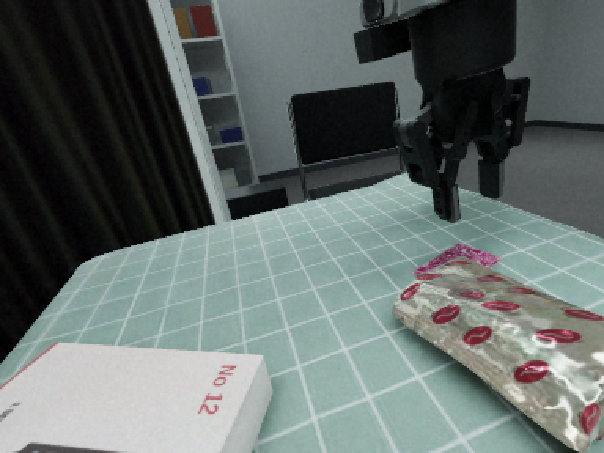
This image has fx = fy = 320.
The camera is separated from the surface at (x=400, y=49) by 27.5 centimetres.
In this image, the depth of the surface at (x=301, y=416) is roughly 21.4 centimetres.
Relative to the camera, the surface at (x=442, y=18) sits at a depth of 20.5 centimetres.
